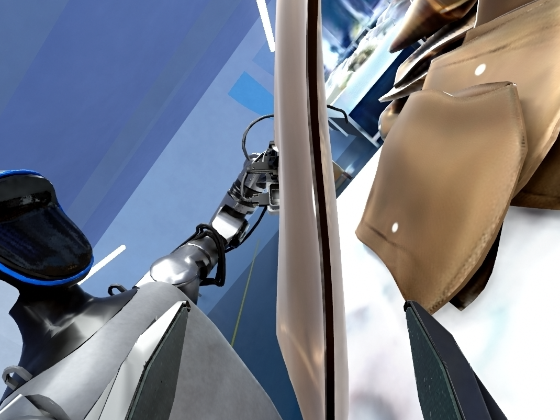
Please determine whether the spot at pixel (310,319) is closer to the camera than the spot at pixel (388,224).

yep

Please give distance of the spot at pixel (507,103) from the spot at pixel (157,273). Measure in centimeters.

50.6

distance the spot at pixel (68,385) and the spot at pixel (310,319)
Measure in centimeters.

20.4

Which one's further back, the spot at pixel (47,419) or the spot at pixel (550,76)?

spot at pixel (550,76)

Q: distance between the spot at pixel (388,224) and the spot at pixel (550,76), in centimeters?

32.6

So how far away from us is the spot at pixel (68,385) in this picture, in centimeters?

27.7

What's the distance to the spot at pixel (507,103) from the camera position, in centimeters?

35.3

